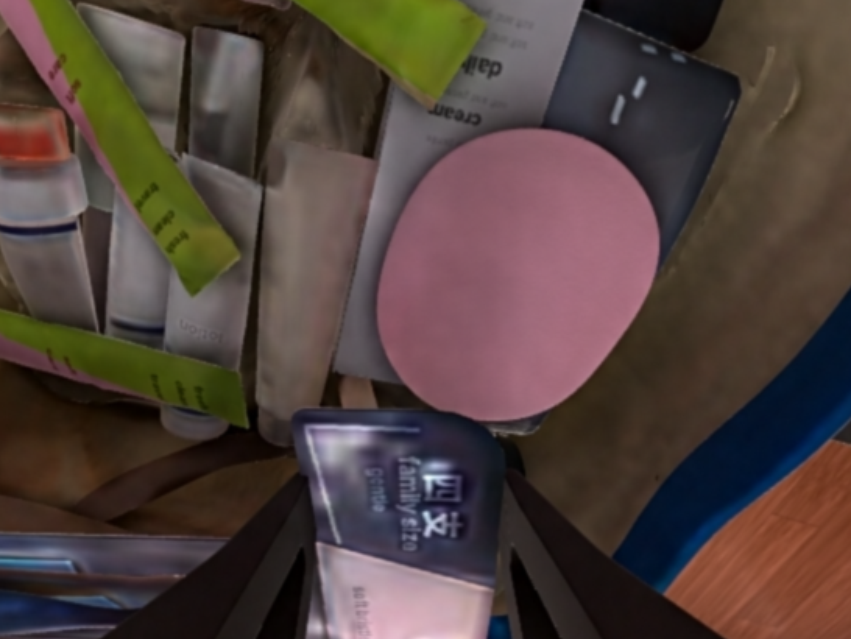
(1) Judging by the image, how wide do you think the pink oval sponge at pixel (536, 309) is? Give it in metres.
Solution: The pink oval sponge at pixel (536, 309): about 0.082 m.
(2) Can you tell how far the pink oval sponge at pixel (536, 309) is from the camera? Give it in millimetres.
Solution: It's 178 mm away.
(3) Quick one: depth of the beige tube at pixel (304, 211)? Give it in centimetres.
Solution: I'd estimate 17.6 cm.
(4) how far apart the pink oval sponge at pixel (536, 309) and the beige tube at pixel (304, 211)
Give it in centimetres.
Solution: Straight line: 8.3 cm.
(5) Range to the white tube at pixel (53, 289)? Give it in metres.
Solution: It's about 0.187 m away.
